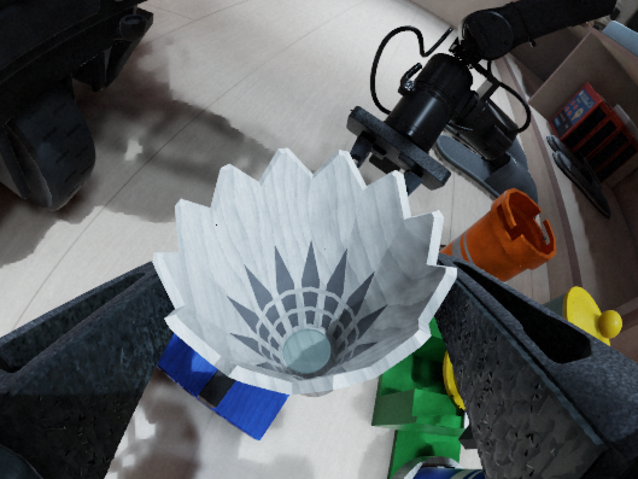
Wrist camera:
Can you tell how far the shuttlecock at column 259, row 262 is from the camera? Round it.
approx. 10 centimeters
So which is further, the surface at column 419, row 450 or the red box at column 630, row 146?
the red box at column 630, row 146
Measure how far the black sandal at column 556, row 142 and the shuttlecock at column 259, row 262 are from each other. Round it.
approx. 92 centimeters
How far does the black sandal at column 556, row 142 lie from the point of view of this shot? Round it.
approx. 69 centimeters
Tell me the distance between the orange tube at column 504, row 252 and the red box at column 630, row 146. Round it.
approx. 91 centimeters
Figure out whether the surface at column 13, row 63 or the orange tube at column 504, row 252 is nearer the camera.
the surface at column 13, row 63
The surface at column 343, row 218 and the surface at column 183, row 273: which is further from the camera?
the surface at column 343, row 218
